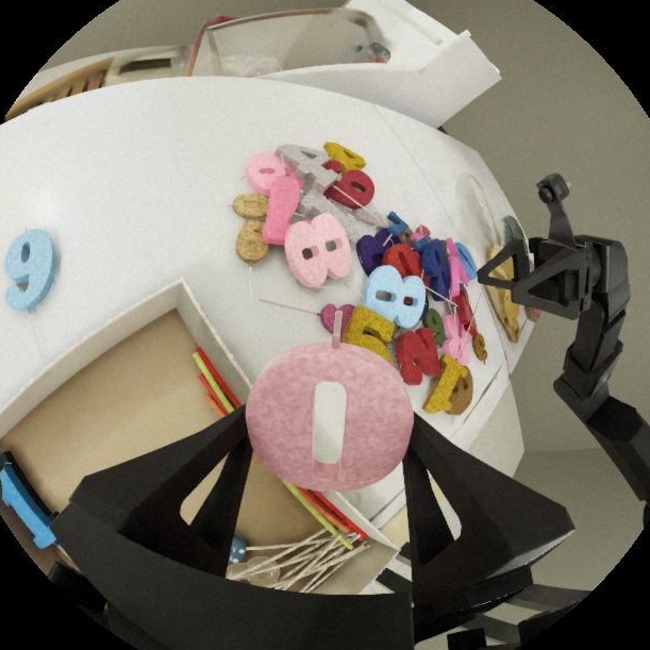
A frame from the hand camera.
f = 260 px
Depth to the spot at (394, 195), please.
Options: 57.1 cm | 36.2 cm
36.2 cm

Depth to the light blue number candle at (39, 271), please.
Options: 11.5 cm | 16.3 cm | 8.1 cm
11.5 cm

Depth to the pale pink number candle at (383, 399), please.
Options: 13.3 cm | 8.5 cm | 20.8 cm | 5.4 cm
8.5 cm

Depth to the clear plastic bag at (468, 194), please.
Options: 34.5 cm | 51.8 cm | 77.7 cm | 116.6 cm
51.8 cm

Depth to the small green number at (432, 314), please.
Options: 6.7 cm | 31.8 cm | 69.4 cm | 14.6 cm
31.8 cm

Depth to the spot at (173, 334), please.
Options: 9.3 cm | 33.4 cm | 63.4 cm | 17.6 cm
17.6 cm

